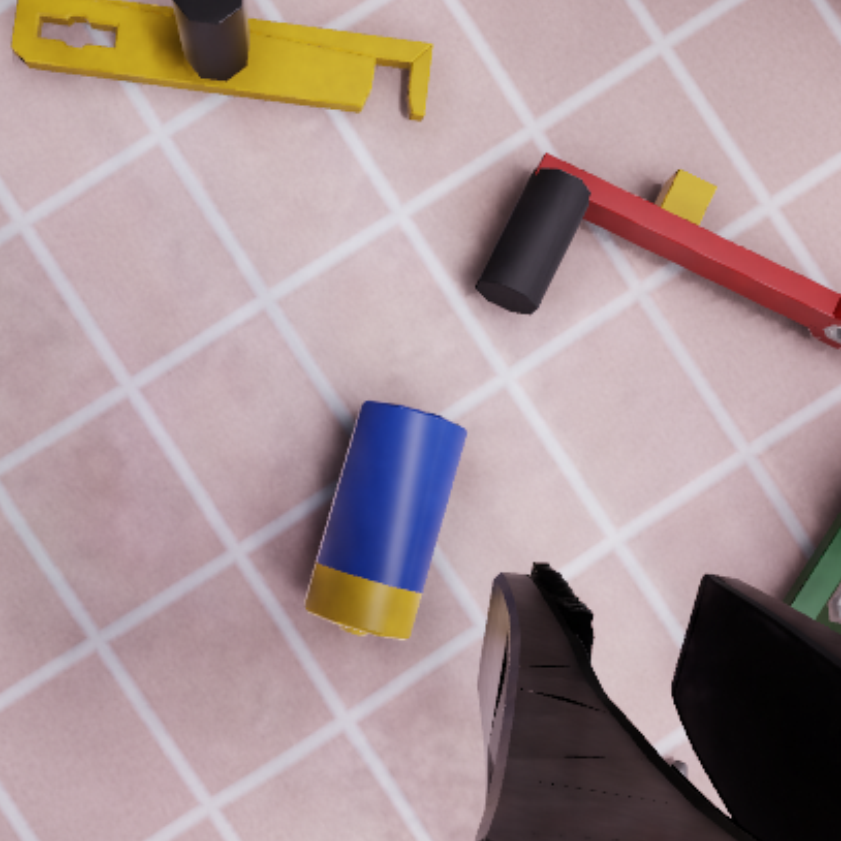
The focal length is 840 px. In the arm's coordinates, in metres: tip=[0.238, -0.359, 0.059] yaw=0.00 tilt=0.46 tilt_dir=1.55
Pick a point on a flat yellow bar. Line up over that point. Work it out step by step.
Flat yellow bar: pixel (263, 56)
Spot straight below the gripper: (475, 577)
Error right in the picture ≈ -0.054 m
Error up in the picture ≈ 0.124 m
Picture right, in the arm's axes = (cos(yaw), sin(yaw)) = (cos(0.00), sin(0.00)) = (1.000, 0.000)
Picture up, in the arm's axes = (-sin(yaw), cos(yaw)) = (0.000, 1.000)
Move = error right × picture right + error up × picture up = -0.054 × (1.000, 0.000) + 0.124 × (0.000, 1.000) = (-0.054, 0.124) m
Target = tip + move = (0.238, -0.359) + (-0.054, 0.124) = (0.184, -0.235) m
Length of the move = √((-0.054)² + 0.124²) = 0.135 m
Lined up before moving (within 0.02 m)? 0.135 ≥ 0.02, so no
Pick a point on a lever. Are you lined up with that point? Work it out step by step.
Lever: pixel (759, 282)
Spot straight below the gripper: (475, 577)
Error right in the picture ≈ 0.062 m
Error up in the picture ≈ 0.070 m
Picture right, in the arm's axes = (cos(yaw), sin(yaw)) = (cos(0.00), sin(0.00)) = (1.000, 0.000)
Picture up, in the arm's axes = (-sin(yaw), cos(yaw)) = (0.000, 1.000)
Move = error right × picture right + error up × picture up = 0.062 × (1.000, 0.000) + 0.070 × (0.000, 1.000) = (0.062, 0.070) m
Target = tip + move = (0.238, -0.359) + (0.062, 0.070) = (0.300, -0.289) m
Length of the move = √(0.062² + 0.070²) = 0.094 m
Lined up (within 0.02 m)? 0.094 ≥ 0.02, so no
